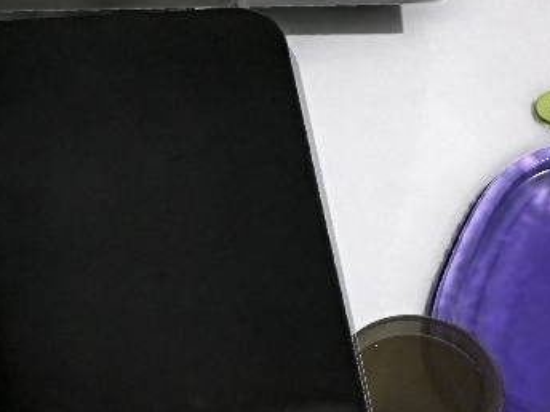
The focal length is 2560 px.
Question: Report the depth value at the dispenser lid located at <210, 352>. Give it in inches.
Answer: 32.3 inches

Question: Along the viewing direction, how far away is pixel <381, 243>, in inches?
Answer: 46.3 inches

Question: Report the depth value at pixel <413, 47>. Give it in inches.
Answer: 49.1 inches

Question: Distance from camera to pixel <143, 269>: does it exceed 50 inches?
Answer: no

Question: how about pixel <498, 16>, is it farther than 100 inches from the camera
Answer: no

Question: I'd like to know the distance between pixel <413, 47> and the dispenser lid located at <210, 352>. Give it in inches.
Answer: 17.9 inches

Question: distance camera pixel <349, 337>
Give it in inches.
Answer: 32.7 inches

Question: Which would the camera see as farther away: pixel <470, 187> or pixel <176, 181>?
Answer: pixel <470, 187>

